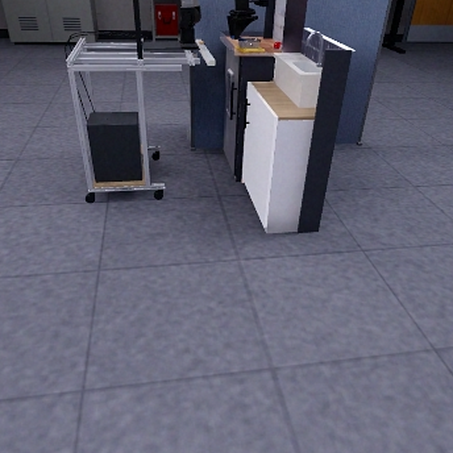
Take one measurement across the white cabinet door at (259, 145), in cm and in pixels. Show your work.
True span ~ 47.8 cm
Edge pixels: (258, 215), (261, 96)
Span in pixels = sqrt((261 - 258)**2 + (215 - 96)**2) = 119 px
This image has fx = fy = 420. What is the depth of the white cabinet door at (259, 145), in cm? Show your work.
Distance from the camera = focal length * true span / span in pixels = 420 * 47.8 / 119 = 168.7 cm
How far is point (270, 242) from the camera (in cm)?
167.5
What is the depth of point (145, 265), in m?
1.53
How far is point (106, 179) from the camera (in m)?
1.85
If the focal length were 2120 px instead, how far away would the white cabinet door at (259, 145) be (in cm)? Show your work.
Distance from the camera = focal length * true span / span in pixels = 2120 * 47.8 / 119 = 851.6 cm
